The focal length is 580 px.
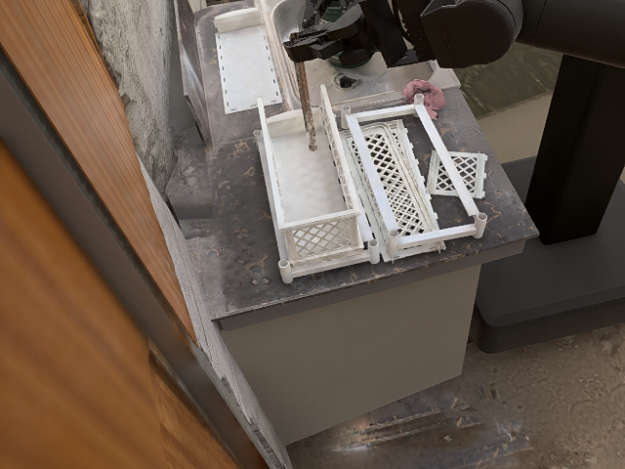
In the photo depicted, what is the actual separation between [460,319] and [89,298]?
1.123 m

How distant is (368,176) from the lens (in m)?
1.163

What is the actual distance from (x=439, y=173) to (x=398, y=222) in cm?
16.6

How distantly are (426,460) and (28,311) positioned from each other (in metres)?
1.440

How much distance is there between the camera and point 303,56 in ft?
2.761

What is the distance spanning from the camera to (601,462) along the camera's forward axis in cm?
151.8

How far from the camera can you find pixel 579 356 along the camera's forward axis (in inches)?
67.07

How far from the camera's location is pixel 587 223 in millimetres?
1600

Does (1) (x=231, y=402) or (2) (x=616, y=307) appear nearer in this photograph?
(1) (x=231, y=402)

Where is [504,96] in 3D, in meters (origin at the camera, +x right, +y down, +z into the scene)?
(0.808, -0.582, 2.431)

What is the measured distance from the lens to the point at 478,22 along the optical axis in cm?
60.0

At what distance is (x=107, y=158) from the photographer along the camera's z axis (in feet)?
1.969

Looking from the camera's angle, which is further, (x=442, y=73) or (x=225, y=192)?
(x=442, y=73)

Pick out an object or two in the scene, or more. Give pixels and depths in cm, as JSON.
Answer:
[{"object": "white lattice panel", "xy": [407, 182], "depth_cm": 120.4}]

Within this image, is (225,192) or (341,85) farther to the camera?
(341,85)

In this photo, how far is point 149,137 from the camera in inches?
47.16

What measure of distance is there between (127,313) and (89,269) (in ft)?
0.296

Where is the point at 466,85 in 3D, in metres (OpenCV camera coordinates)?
(0.670, -0.648, 2.512)
